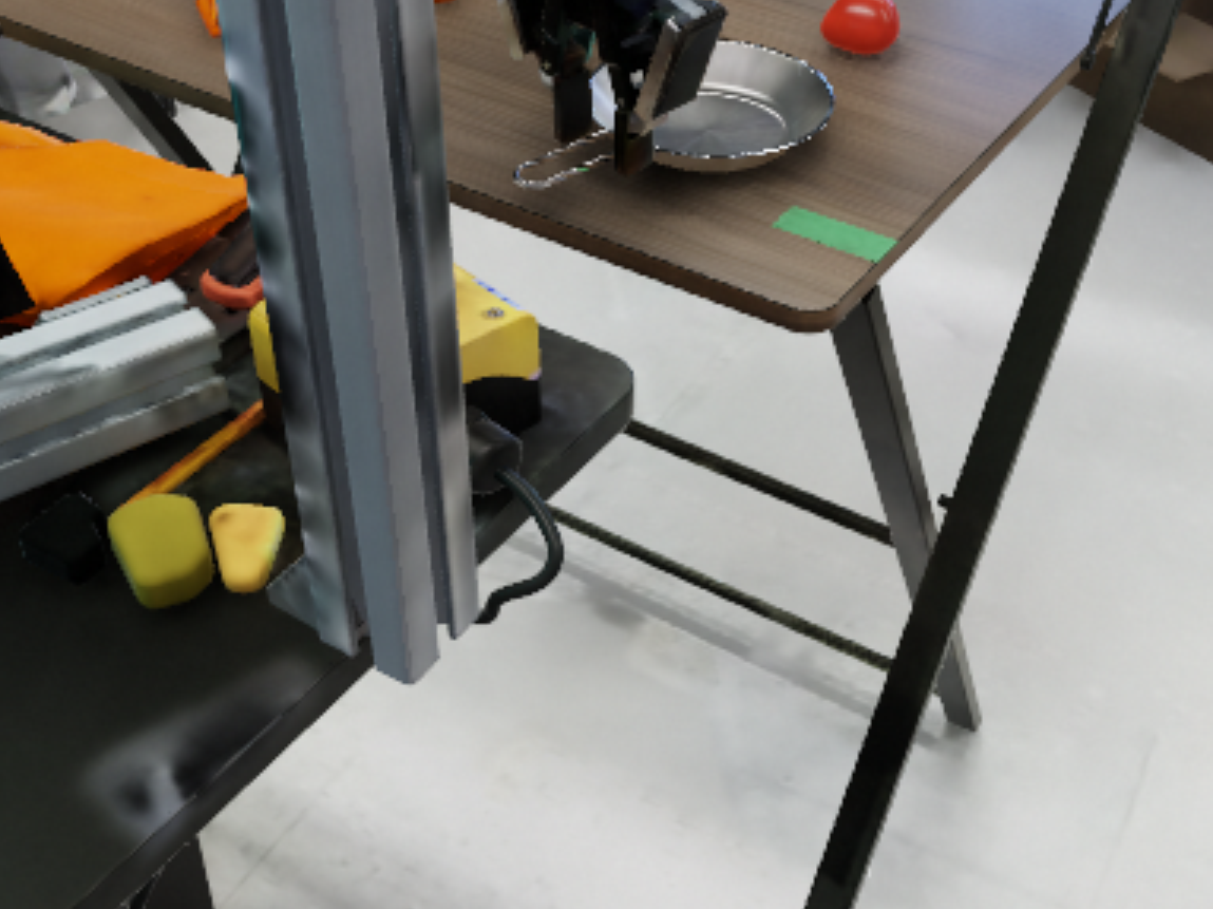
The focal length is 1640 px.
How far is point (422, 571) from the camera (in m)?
0.51
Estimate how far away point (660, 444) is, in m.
1.23
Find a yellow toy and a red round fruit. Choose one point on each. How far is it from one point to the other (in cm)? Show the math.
Yellow toy: pixel (235, 549), depth ≈ 55.6 cm
Red round fruit: pixel (878, 23), depth ≈ 97.7 cm
Gap across the image ≈ 35.8 cm
Depth gap = 97.7 − 55.6 = 42.1 cm
Straight-line distance = √(gap across the image² + depth gap²) = √(35.8² + 42.1²) = 55.3 cm
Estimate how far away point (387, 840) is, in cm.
136.0
